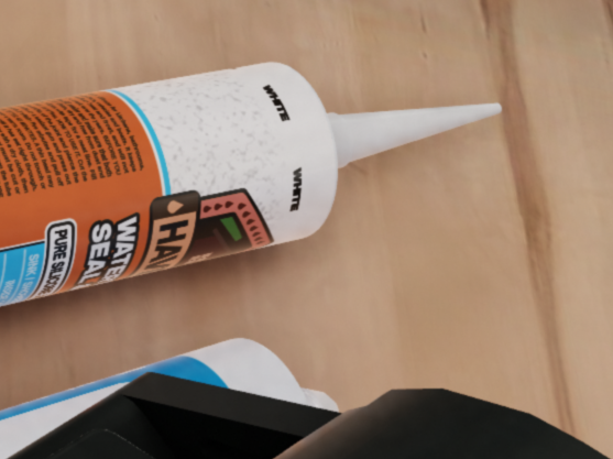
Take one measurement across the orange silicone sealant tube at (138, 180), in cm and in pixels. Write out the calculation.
Actual size ≈ 4.7 cm
Endpoints: (123, 87), (154, 271)
Size in the image = √((154 - 123)² + (271 - 87)²) = 187 px
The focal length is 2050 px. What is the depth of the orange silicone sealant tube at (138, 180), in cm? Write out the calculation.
Depth = focal length · actual size / size in the image = 2050 · 4.7 / 187 = 51.5 cm
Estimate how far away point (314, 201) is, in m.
0.528
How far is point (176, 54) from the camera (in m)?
0.586
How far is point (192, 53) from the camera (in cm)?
58.8
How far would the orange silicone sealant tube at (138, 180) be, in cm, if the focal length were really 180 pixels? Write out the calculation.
Depth = focal length · actual size / size in the image = 180 · 4.7 / 187 = 4.5 cm
